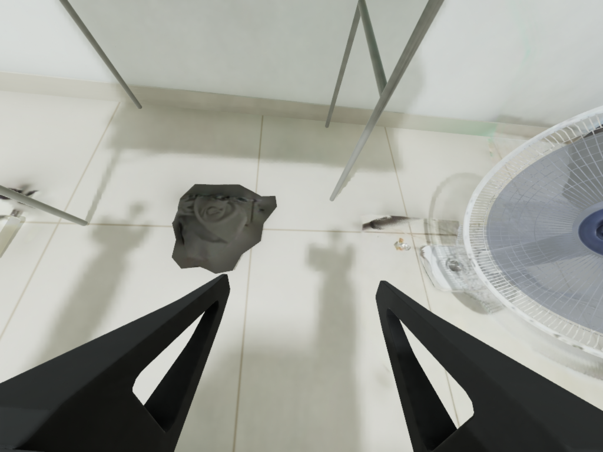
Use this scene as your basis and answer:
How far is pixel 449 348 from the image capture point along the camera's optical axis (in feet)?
0.189

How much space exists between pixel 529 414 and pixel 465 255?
816 millimetres

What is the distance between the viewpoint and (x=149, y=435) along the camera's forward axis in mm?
61

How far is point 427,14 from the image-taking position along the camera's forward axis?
25.9 cm

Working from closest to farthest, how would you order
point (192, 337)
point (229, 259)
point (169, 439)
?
point (169, 439) < point (192, 337) < point (229, 259)

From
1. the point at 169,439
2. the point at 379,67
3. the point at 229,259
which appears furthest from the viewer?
the point at 229,259

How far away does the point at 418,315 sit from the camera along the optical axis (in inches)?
2.84

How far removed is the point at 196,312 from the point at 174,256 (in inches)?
24.33

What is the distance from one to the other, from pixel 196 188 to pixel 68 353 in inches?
27.60

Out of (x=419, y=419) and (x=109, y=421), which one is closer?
(x=109, y=421)

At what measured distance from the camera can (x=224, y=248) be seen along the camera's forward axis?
0.605 meters

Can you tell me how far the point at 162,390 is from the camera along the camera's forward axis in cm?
7.8

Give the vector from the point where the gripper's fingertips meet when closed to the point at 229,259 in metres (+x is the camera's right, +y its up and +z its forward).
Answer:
(-0.233, -0.074, 0.491)

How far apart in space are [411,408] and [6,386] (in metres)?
0.120

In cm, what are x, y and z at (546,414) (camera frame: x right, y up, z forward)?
(5.0, -3.8, 3.8)

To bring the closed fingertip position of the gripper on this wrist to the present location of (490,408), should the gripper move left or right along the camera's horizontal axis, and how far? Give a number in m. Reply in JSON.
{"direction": "right", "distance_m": 0.046}

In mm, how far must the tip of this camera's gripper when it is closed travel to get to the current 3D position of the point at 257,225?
564

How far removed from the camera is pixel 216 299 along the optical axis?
0.098 meters

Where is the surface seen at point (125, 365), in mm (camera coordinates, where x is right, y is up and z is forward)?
(-47, -38, 50)

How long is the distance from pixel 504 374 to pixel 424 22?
0.413 m

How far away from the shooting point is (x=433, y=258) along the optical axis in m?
0.661

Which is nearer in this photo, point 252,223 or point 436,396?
point 436,396

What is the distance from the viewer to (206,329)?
0.093 m

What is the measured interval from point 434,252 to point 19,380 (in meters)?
0.827

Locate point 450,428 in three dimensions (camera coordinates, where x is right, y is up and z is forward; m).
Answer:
(0.057, -0.077, 0.071)

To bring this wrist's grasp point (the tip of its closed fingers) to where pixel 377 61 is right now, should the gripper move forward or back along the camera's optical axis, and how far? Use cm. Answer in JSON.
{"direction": "forward", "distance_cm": 29.0}

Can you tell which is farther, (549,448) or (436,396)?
(436,396)
